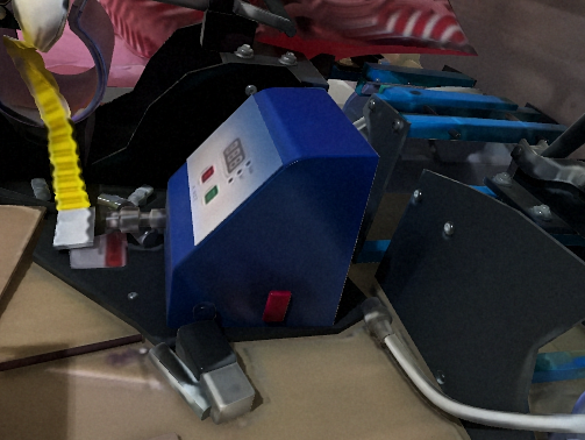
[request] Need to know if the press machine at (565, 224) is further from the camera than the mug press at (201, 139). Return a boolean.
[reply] False
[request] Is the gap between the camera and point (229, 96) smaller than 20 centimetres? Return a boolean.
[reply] False
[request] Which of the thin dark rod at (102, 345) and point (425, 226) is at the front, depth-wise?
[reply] The thin dark rod at (102, 345)
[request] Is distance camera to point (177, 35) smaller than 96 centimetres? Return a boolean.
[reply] True
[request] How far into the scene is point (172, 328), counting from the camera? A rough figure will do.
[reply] Approx. 29 centimetres
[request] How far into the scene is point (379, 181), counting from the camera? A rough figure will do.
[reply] Approx. 37 centimetres
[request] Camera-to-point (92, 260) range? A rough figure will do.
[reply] Approx. 32 centimetres
